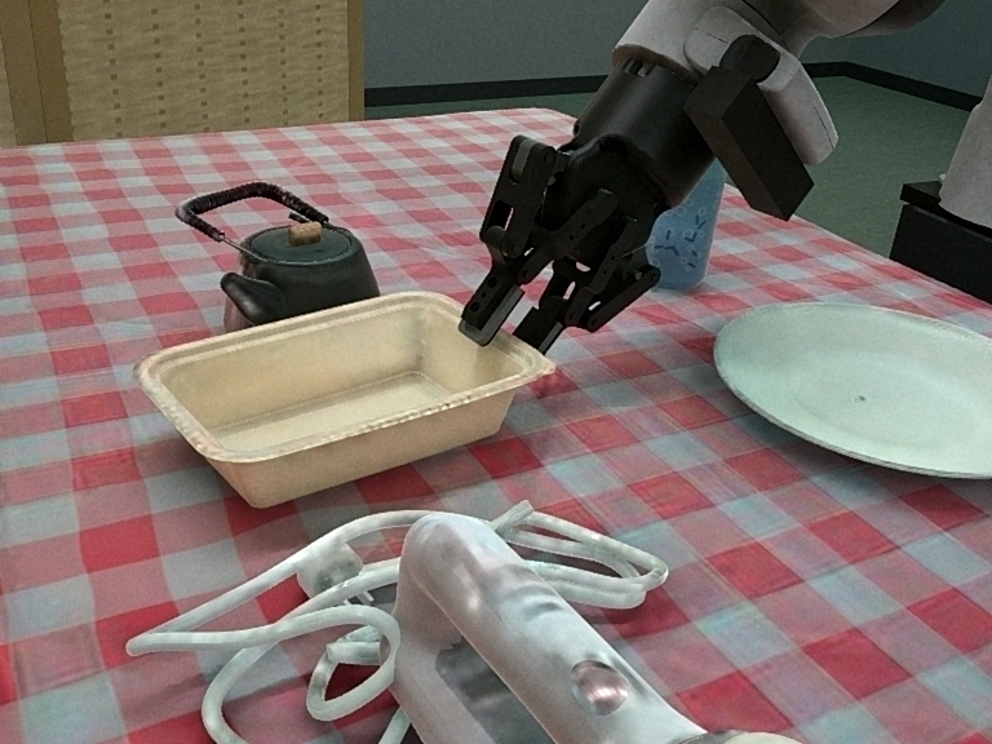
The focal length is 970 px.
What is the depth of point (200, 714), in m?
0.351
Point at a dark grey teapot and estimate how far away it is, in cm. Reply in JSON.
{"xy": [247, 305], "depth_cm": 54.9}
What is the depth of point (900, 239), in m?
0.955
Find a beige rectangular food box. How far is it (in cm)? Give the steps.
Location: (332, 404)
Edge pixels: (183, 436), (533, 348)
Apparent span = √((533 − 183)² + (436 − 348)²) = 361 px
True span ≈ 18.6 cm
Distance = focal length × true span ÷ apparent span = 970 × 18.6 ÷ 361 = 50.0 cm
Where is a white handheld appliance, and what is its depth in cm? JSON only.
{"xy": [517, 642], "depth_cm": 26.9}
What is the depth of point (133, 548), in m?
0.430
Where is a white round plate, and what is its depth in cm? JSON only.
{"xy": [814, 368], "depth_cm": 60.6}
